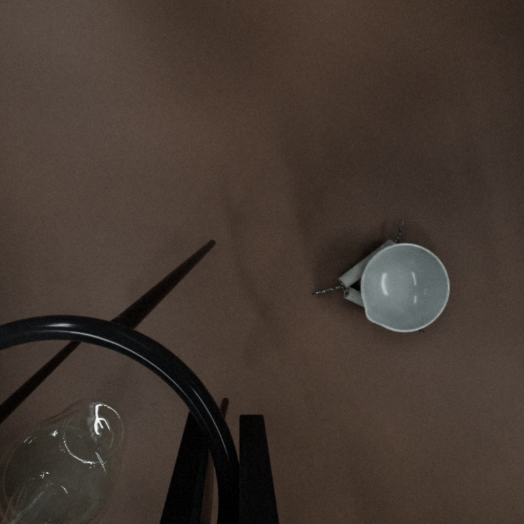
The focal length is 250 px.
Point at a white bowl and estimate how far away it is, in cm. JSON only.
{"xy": [410, 303], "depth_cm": 20.1}
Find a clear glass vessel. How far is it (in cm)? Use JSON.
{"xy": [82, 482], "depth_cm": 15.7}
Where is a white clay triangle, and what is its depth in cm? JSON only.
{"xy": [350, 295], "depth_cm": 20.5}
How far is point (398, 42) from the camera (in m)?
0.22
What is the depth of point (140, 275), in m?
0.21
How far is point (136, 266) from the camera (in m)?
0.21
